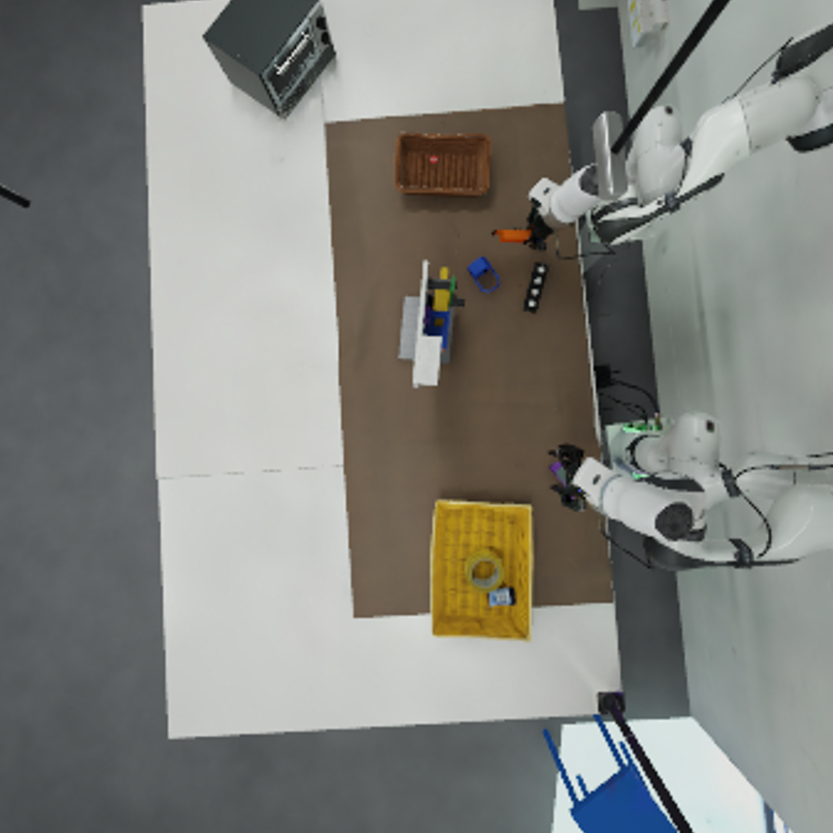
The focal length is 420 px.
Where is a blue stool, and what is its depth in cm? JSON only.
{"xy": [624, 782], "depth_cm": 155.0}
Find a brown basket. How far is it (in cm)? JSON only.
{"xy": [463, 179], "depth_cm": 136.1}
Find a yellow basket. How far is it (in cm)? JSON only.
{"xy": [453, 599], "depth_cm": 128.4}
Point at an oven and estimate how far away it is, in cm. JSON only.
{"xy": [258, 35], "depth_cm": 121.9}
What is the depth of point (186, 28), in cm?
142.9
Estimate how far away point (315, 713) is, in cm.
129.4
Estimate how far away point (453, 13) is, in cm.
141.2
